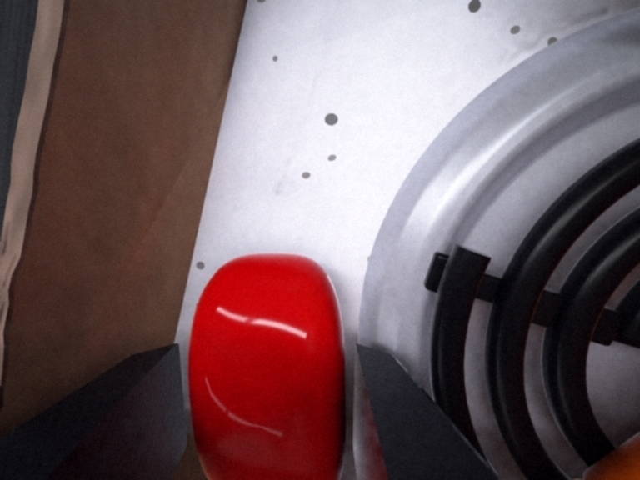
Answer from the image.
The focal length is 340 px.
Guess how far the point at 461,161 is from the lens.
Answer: Close to 6.8 centimetres.
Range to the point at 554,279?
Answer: It's about 7.3 centimetres away.
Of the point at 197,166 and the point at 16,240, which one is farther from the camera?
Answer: The point at 197,166, it's more distant.
